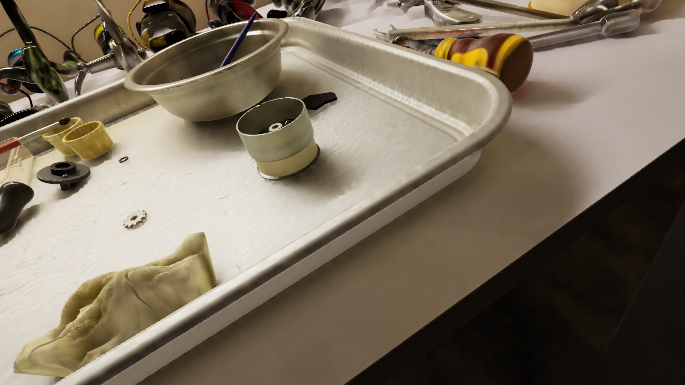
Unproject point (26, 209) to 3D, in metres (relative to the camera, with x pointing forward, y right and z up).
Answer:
(0.248, -0.220, -0.012)

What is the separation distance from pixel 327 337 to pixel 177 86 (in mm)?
191

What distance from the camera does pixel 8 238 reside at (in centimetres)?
22.4

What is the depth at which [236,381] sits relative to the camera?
0.12 metres

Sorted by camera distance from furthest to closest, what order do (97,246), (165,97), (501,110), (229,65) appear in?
(165,97), (229,65), (97,246), (501,110)

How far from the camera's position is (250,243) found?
0.552 ft

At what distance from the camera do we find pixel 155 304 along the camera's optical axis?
0.421 feet

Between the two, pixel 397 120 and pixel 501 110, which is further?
pixel 397 120

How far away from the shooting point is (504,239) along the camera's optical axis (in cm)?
13.9

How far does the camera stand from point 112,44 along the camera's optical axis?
0.41 meters

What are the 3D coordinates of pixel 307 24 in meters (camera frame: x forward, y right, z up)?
(0.335, -0.033, 0.161)

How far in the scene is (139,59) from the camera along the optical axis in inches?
16.84

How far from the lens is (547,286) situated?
0.79 metres

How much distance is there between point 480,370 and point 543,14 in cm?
75.0

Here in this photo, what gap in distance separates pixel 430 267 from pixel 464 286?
1.5 centimetres

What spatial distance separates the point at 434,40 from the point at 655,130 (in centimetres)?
17.7

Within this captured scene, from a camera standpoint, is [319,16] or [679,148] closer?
[679,148]
